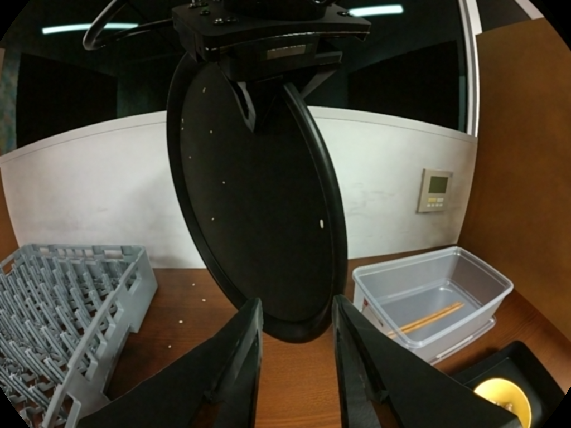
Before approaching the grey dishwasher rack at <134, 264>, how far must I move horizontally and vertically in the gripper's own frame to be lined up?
0.302 m to the left / 0.153 m down
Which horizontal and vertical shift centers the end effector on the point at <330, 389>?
0.056 m to the right / 0.257 m down
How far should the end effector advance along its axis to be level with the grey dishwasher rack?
0.227 m
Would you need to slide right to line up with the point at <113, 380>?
no
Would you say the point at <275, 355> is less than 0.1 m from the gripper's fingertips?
no
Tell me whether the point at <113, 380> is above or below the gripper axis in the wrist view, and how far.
0.252 m down
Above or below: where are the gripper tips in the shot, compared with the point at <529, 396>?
above
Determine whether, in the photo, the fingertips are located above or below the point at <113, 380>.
above
